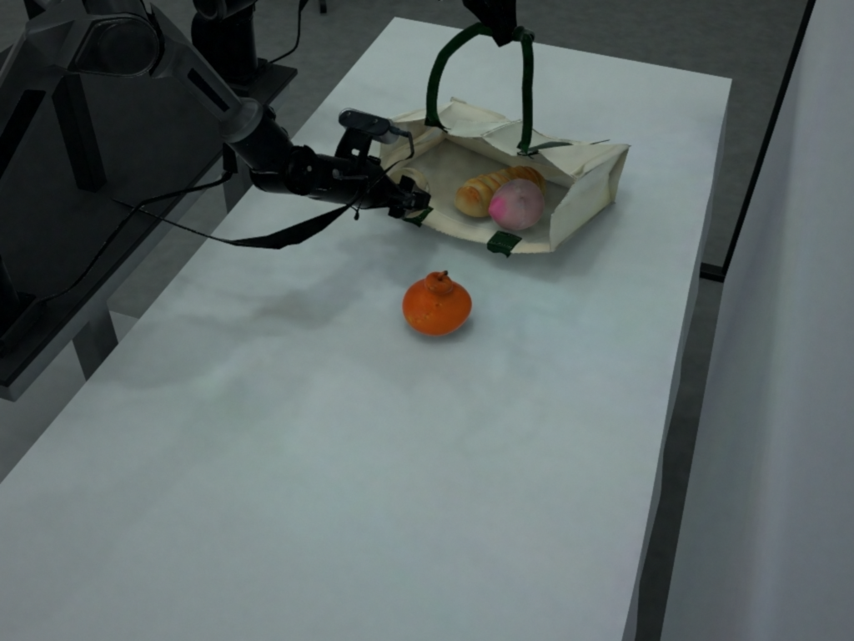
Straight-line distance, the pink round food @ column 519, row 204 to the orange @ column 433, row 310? approximately 0.21 metres
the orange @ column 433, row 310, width approximately 0.08 metres
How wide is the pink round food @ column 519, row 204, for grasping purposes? approximately 0.08 metres
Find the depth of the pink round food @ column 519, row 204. approximately 1.26 metres
